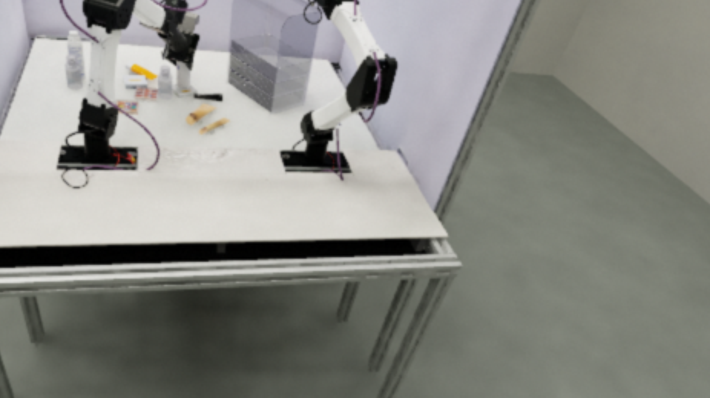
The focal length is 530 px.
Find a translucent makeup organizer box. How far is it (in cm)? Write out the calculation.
Location: (289, 46)
Edge pixels: (228, 42), (312, 57)
Size in the image = √((312 - 228)² + (57 - 42)²) = 85 px
Actual size ≈ 29.4 cm
Distance from the camera = focal length · actual size / size in the image = 530 · 29.4 / 85 = 183.3 cm
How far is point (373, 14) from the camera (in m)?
1.913
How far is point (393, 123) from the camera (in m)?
1.750
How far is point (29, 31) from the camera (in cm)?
193.7
